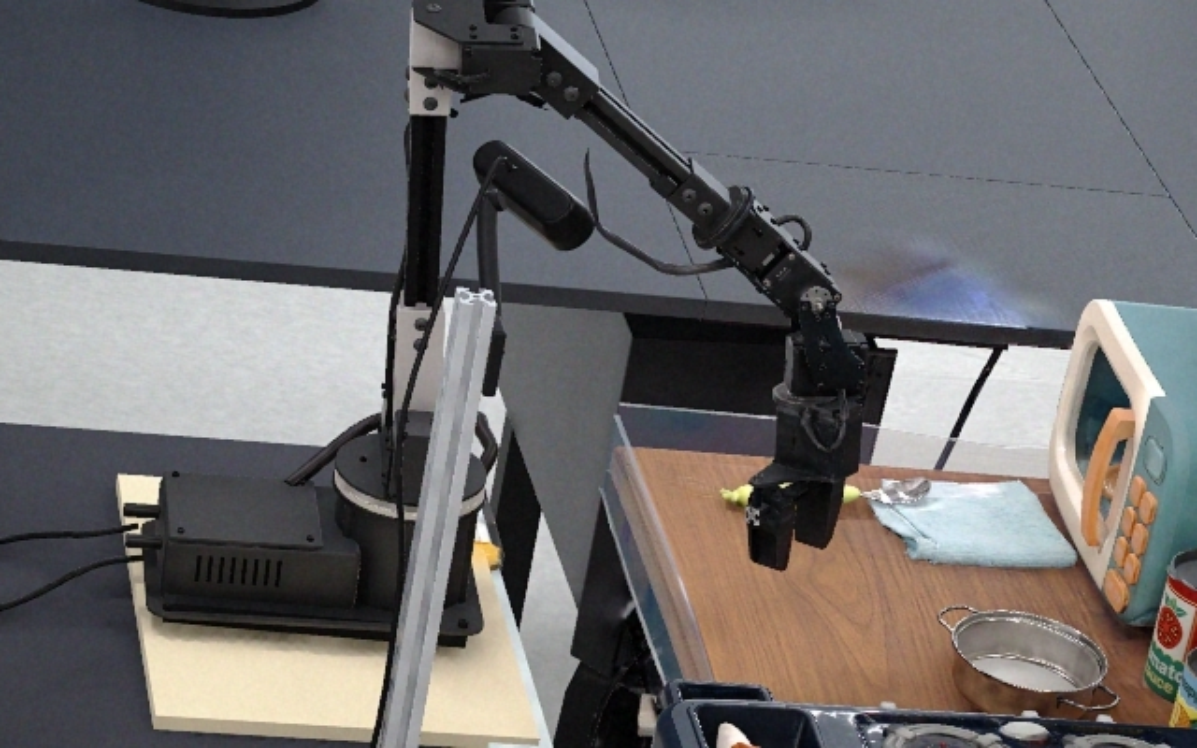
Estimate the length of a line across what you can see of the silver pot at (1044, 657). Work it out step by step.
True size ≈ 9.8 cm
Edge pixels: (954, 658), (1107, 669)
Size in pixels = sqrt((1107 - 954)^2 + (669 - 658)^2) = 153 px
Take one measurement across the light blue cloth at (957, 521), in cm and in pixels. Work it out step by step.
True size ≈ 12.6 cm
Edge pixels: (877, 520), (1054, 524)
Size in pixels = sqrt((1054 - 877)^2 + (524 - 520)^2) = 177 px
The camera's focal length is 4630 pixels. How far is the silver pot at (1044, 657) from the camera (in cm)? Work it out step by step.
Distance from the camera = focal length * true size / size in pixels = 4630 * 9.8 / 153 = 296.6 cm
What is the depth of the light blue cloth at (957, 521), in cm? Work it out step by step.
Distance from the camera = focal length * true size / size in pixels = 4630 * 12.6 / 177 = 329.6 cm
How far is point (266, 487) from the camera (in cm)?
287.7
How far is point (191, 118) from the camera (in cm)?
340.4
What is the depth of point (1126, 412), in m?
3.042
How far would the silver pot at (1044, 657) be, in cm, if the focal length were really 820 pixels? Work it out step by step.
Distance from the camera = focal length * true size / size in pixels = 820 * 9.8 / 153 = 52.5 cm
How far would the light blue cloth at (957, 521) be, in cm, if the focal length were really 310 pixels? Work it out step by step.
Distance from the camera = focal length * true size / size in pixels = 310 * 12.6 / 177 = 22.1 cm
